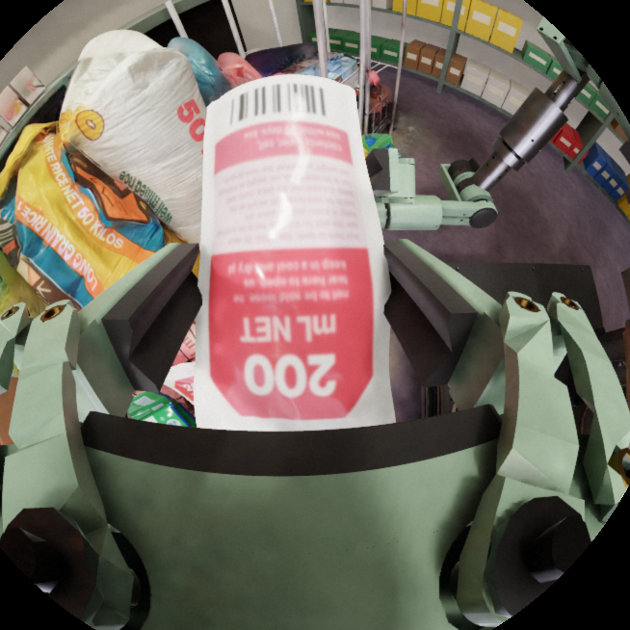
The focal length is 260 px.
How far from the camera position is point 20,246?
0.811 feet

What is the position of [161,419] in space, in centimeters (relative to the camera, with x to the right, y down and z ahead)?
(-22.4, 15.9, 32.2)

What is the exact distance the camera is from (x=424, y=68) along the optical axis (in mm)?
989

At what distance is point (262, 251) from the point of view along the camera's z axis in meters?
0.07

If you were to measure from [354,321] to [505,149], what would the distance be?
0.46 meters

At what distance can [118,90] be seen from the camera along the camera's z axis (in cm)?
18.7

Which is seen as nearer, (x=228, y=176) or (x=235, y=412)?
(x=228, y=176)

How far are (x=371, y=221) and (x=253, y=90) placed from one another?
0.06m

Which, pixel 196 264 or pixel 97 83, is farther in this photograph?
pixel 196 264

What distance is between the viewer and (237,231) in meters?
0.07

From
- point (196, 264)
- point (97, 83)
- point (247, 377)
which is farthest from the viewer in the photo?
point (196, 264)

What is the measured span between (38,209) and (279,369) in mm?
558

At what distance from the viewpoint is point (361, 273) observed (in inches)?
3.24

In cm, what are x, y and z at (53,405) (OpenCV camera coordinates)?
(-2.8, 1.0, 1.7)

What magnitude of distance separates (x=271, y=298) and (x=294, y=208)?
0.03 metres

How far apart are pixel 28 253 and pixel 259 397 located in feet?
1.79

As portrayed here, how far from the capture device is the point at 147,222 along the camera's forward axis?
1.364 ft

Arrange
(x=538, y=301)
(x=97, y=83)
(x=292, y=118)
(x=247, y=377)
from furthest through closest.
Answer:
(x=538, y=301)
(x=97, y=83)
(x=247, y=377)
(x=292, y=118)

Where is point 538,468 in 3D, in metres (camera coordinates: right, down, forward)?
(0.021, 0.015, 0.015)

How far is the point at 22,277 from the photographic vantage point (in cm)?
26.2

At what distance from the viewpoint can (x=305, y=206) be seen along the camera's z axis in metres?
0.07

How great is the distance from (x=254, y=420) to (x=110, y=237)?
19.69 inches
